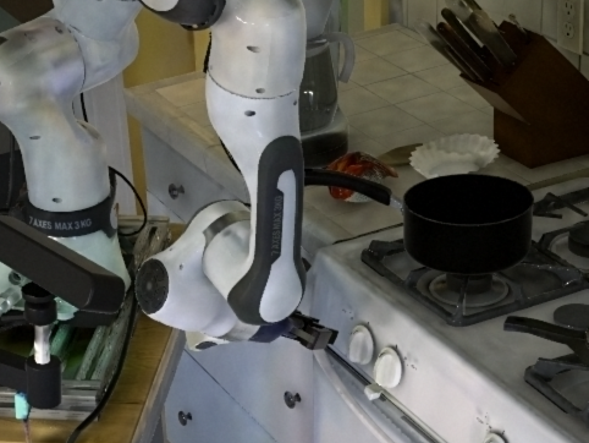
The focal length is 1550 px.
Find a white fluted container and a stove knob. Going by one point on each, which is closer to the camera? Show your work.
White fluted container: at (452, 149), depth ~ 259.8 cm
Stove knob: at (358, 346), depth ~ 223.6 cm
Depths: 223.6 < 259.8
Closer: stove knob
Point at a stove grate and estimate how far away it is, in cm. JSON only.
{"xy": [373, 255], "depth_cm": 232.9}
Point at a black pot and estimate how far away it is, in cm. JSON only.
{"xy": [499, 240], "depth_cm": 217.4}
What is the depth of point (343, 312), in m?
2.295
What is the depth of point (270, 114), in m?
1.766
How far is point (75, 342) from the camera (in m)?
2.103
